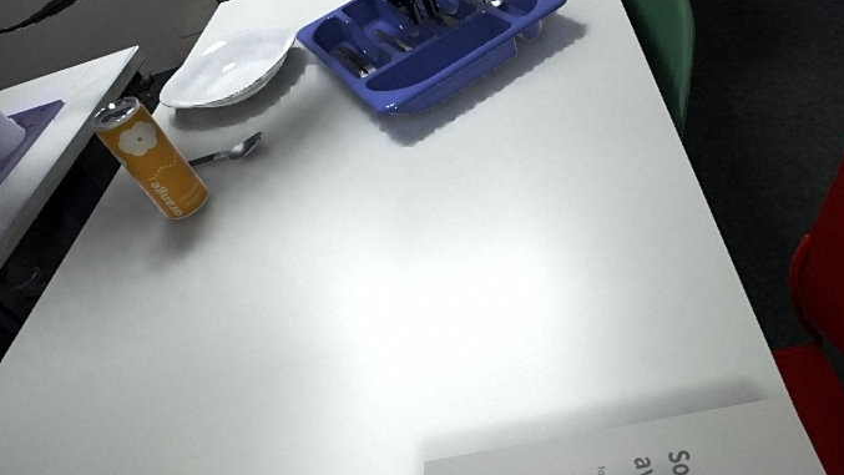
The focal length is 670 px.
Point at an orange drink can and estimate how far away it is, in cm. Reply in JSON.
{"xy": [156, 157], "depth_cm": 76.8}
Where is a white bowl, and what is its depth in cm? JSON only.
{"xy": [223, 62], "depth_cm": 111.1}
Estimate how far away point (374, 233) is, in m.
0.688
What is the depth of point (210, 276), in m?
0.719
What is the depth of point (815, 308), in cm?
69.7
